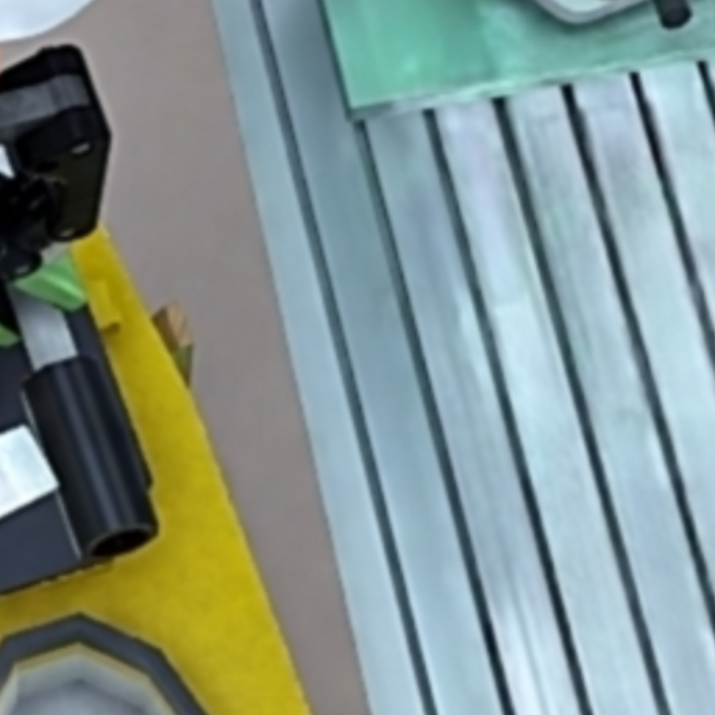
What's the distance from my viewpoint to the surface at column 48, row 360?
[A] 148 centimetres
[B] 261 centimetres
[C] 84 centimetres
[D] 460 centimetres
[C]

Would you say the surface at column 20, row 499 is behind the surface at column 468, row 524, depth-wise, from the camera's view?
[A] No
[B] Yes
[A]

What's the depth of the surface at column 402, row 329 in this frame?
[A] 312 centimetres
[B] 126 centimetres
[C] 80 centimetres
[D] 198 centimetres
[B]

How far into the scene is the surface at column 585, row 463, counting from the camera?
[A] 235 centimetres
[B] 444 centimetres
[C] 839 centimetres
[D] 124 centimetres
[D]

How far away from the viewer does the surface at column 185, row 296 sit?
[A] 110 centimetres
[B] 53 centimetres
[A]

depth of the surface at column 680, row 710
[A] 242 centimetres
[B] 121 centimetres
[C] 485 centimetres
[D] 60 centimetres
[B]

